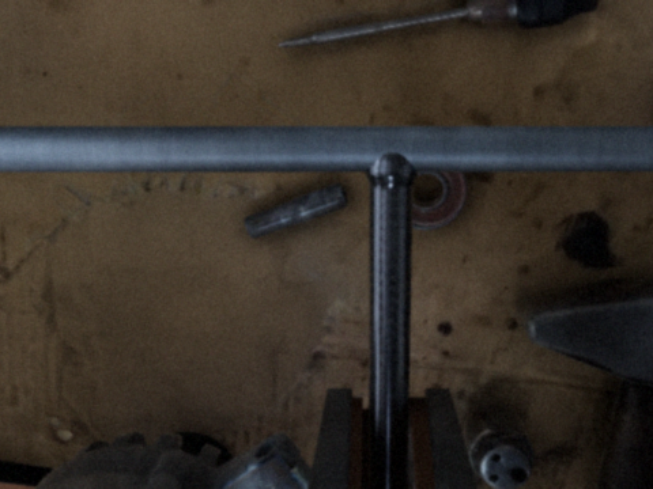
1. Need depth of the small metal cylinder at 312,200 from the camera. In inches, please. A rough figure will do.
~12 in
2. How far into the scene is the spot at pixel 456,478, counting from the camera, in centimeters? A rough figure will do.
~9 cm
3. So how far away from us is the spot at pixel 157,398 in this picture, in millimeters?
~350 mm
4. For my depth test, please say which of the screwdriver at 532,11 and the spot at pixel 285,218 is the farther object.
the spot at pixel 285,218
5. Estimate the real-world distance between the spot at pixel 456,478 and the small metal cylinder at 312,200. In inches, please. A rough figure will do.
~8 in
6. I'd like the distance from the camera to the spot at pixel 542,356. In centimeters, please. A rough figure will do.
~32 cm
